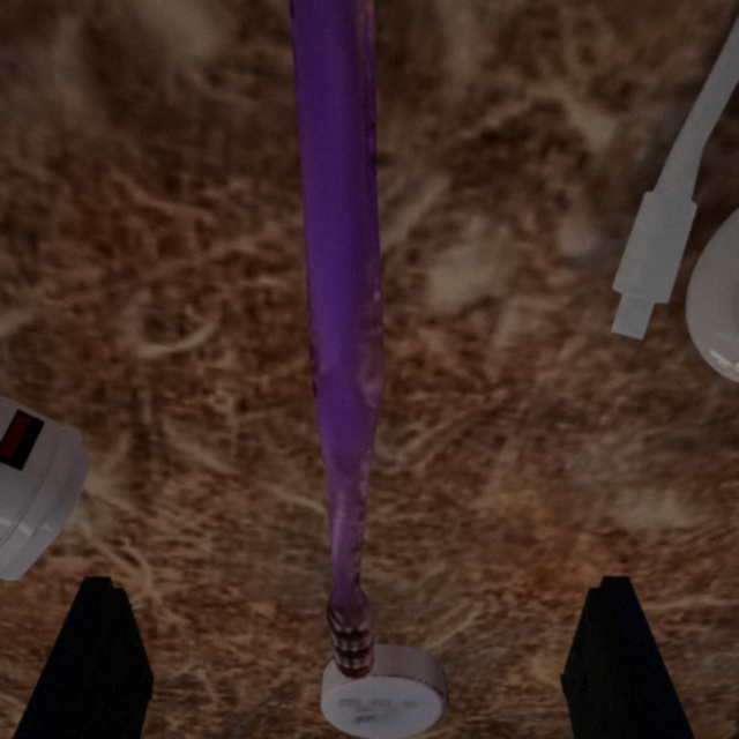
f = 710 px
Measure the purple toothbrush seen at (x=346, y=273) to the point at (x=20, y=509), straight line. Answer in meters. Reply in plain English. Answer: roughly 0.078 m
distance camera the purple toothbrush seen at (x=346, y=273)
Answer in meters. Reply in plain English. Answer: I'd say 0.126 m.
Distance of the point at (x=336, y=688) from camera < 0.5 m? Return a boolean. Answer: True
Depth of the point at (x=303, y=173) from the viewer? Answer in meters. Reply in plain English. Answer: 0.119 m or so.
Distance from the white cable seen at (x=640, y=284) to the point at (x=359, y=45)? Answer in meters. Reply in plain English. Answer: Roughly 0.059 m in a straight line.
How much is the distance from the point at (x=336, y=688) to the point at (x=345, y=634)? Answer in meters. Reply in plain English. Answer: Approximately 0.035 m.
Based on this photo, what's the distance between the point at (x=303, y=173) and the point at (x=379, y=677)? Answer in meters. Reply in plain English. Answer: It comes to 0.151 m.
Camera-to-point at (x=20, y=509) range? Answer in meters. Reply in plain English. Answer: Roughly 0.137 m from the viewpoint.
